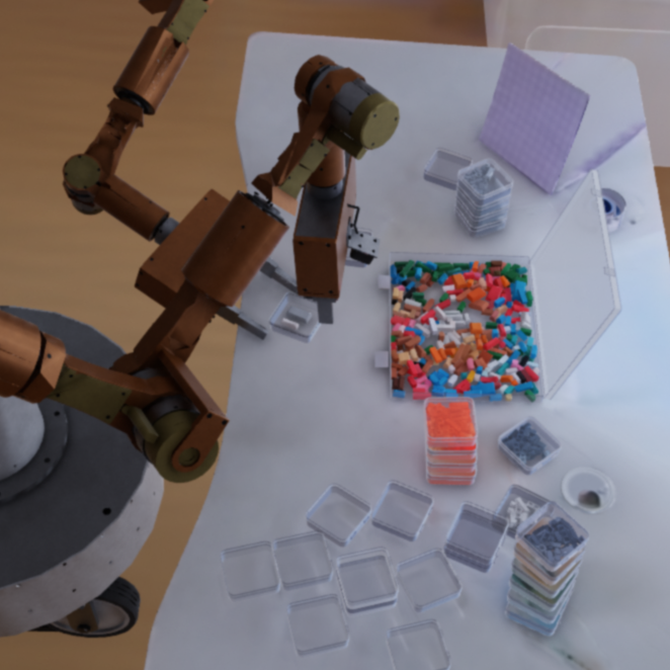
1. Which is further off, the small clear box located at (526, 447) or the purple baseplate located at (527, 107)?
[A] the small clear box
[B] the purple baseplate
[B] the purple baseplate
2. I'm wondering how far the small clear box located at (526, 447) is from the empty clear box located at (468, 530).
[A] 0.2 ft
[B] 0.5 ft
[B] 0.5 ft
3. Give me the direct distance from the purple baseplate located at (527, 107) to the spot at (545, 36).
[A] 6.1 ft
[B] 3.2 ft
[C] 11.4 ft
[B] 3.2 ft
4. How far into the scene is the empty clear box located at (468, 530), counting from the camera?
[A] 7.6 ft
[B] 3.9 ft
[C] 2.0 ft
[B] 3.9 ft
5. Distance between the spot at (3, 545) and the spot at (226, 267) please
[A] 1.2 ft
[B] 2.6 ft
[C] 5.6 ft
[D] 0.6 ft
[B] 2.6 ft
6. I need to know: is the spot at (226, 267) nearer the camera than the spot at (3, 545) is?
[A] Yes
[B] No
[A] Yes
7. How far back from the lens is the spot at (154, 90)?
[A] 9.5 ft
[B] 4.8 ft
[B] 4.8 ft
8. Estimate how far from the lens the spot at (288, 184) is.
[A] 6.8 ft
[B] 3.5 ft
[B] 3.5 ft
